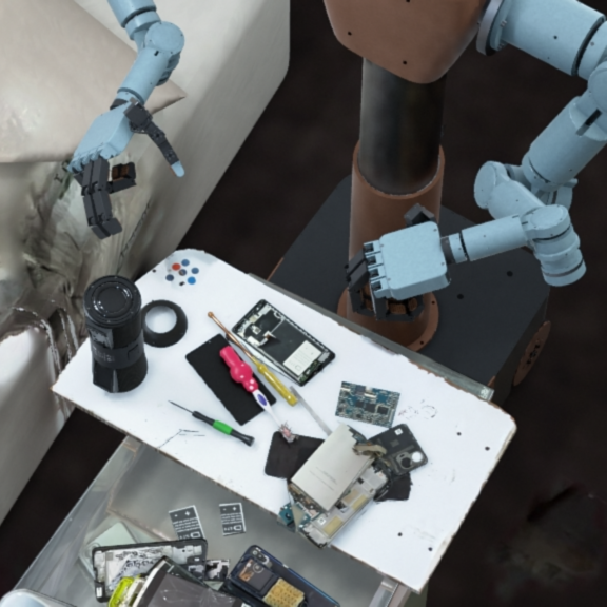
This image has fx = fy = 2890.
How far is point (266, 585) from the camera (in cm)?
430.2
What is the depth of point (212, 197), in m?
5.925
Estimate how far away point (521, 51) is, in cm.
607.2
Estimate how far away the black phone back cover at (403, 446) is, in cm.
447.9
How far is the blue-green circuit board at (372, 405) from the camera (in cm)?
453.4
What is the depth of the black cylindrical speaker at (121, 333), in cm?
444.2
